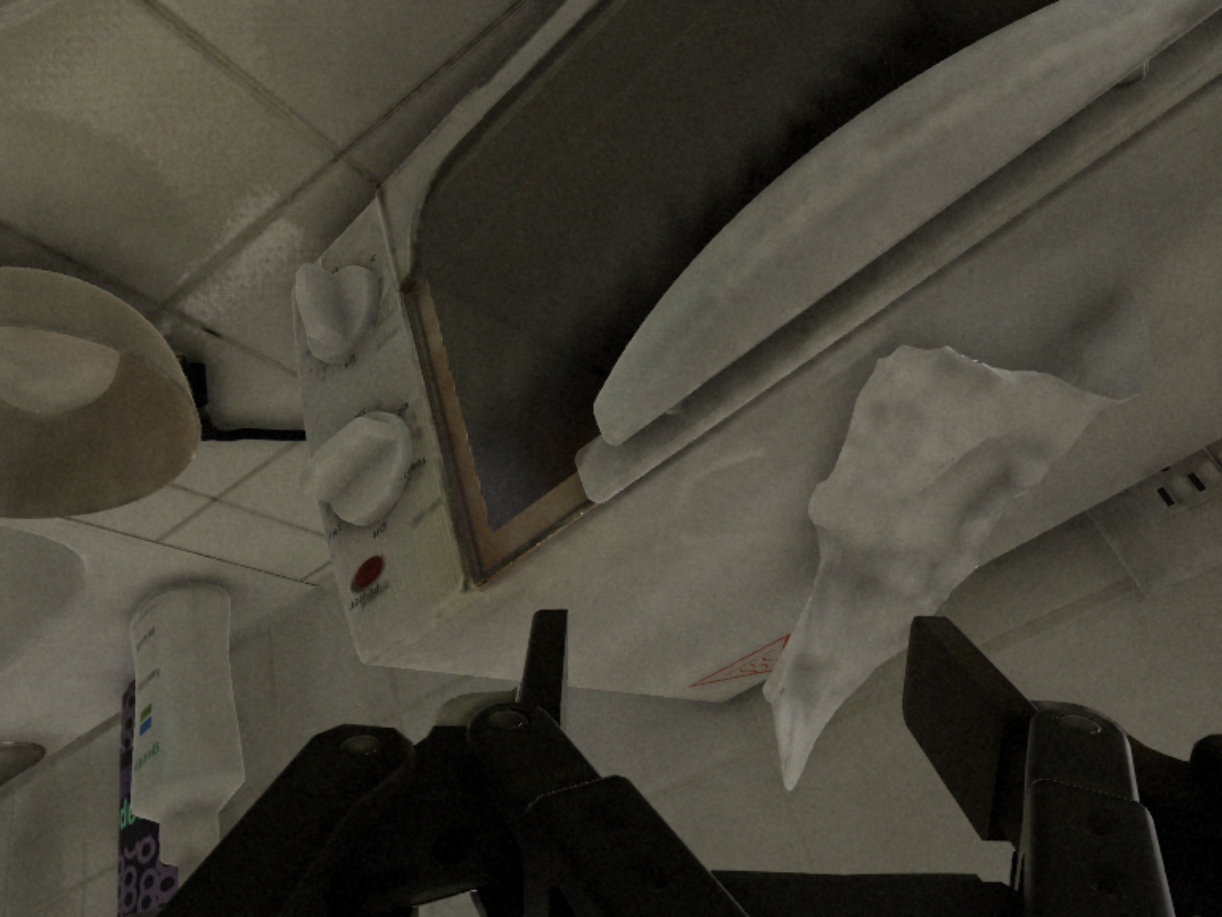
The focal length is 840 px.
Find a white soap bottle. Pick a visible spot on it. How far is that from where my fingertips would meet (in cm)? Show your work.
Where the fingertips would meet: pixel (732, 646), depth ≈ 16.5 cm
White soap bottle: pixel (198, 755), depth ≈ 50.4 cm
Ahead = object depth − fingertip depth = 50.4 − 16.5 = 33.9 cm
Right of the fingertips ≈ -27.0 cm
Down from the fingertips ≈ 14.0 cm
Distance = √(ahead² + right² + down²) = √(33.9² + (-27.0)² + 14.0²) = 45.5 cm
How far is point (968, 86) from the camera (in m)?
0.154
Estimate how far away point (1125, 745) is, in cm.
10.9
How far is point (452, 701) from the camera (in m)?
0.127
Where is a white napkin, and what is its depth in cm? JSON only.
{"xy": [926, 430], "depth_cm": 21.4}
